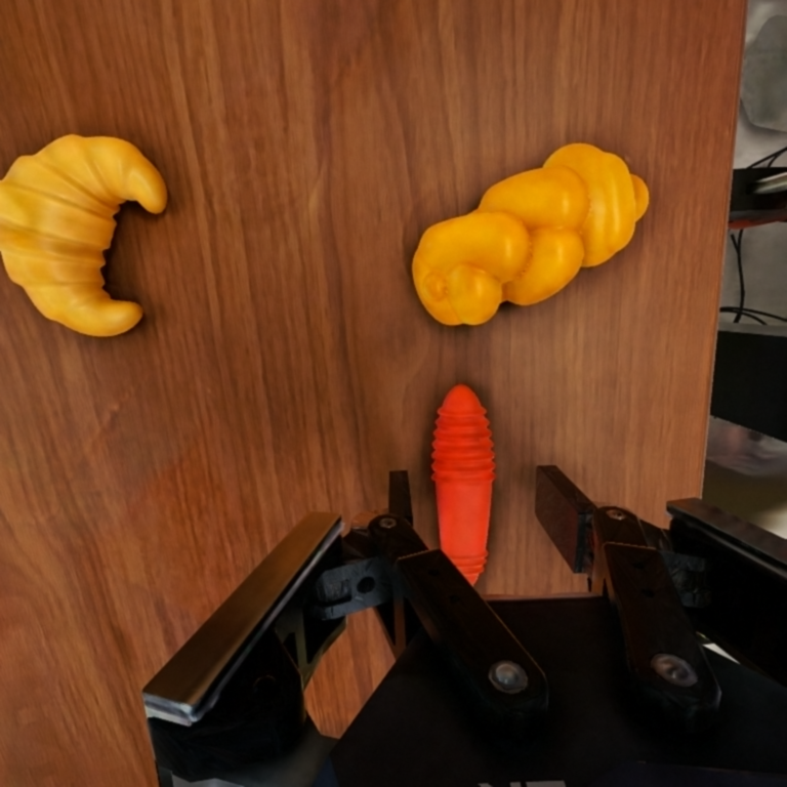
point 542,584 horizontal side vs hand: Right
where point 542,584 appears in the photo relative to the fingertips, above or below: Below
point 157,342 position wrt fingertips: 11.9 cm to the left, 5.6 cm up, 0.7 cm forward
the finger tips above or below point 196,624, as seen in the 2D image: Above
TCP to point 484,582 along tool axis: 0.7 cm
